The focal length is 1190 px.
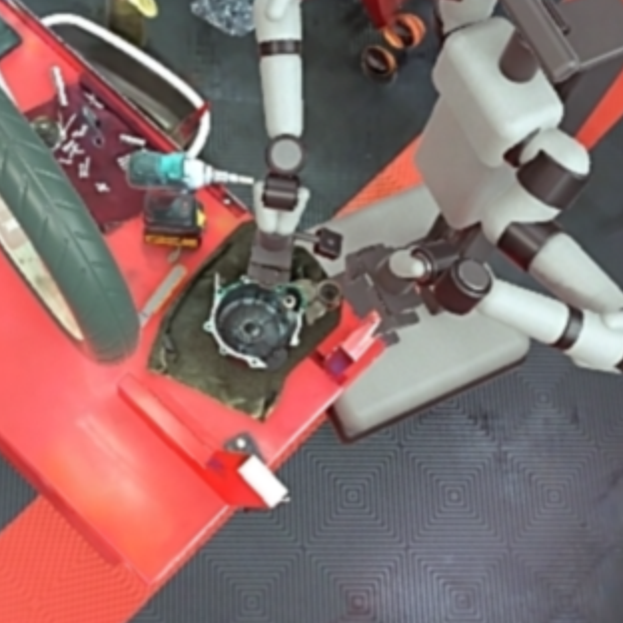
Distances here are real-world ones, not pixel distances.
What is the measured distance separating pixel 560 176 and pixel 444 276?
257 millimetres

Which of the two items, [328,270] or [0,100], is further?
[328,270]

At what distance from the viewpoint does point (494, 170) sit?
1.910m

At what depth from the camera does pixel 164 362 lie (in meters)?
2.092

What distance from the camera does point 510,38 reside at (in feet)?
5.654

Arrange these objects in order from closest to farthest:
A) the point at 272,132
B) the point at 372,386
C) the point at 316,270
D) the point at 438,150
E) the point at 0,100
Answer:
the point at 0,100, the point at 272,132, the point at 438,150, the point at 316,270, the point at 372,386

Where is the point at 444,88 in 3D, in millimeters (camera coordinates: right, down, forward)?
(205, -346, 1859)

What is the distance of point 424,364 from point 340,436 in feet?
0.812

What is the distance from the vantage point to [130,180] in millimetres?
1957

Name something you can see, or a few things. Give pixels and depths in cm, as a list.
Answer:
- engine cover [264, 332]: 213.6 cm

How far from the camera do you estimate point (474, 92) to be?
1.780m

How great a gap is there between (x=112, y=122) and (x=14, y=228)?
19.64 inches

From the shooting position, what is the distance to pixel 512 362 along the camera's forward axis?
2789 millimetres

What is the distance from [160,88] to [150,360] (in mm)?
1077

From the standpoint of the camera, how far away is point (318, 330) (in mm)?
2156

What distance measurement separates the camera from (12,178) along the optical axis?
1.573 meters

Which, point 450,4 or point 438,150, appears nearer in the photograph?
point 450,4

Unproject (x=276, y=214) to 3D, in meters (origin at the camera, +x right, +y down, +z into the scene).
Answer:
(-0.055, -0.151, 1.856)
